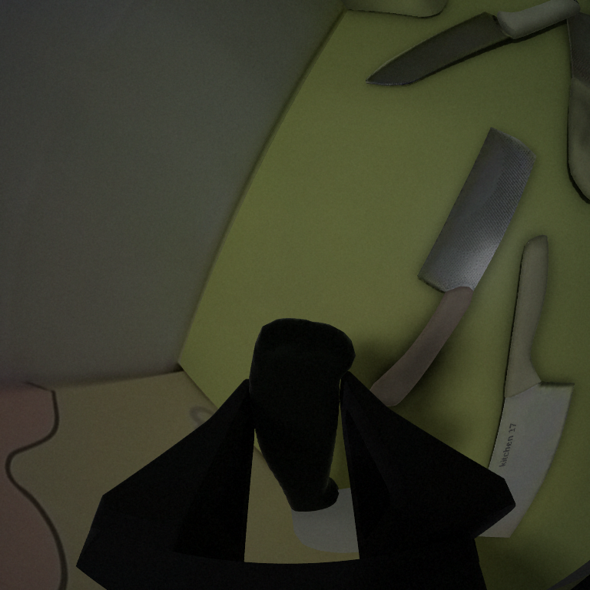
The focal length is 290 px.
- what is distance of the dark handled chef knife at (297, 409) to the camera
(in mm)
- The camera is 94 millimetres from the dark handled chef knife at (297, 409).
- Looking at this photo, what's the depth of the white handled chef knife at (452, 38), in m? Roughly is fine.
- The camera is 0.18 metres from the white handled chef knife at (452, 38).
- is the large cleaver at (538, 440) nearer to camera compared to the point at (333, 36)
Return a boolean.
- True
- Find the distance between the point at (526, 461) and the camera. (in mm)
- The point at (526, 461) sits about 168 millimetres away.
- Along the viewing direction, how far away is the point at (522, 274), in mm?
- 175 millimetres or so.
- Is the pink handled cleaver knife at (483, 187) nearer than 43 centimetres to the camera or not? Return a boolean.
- True
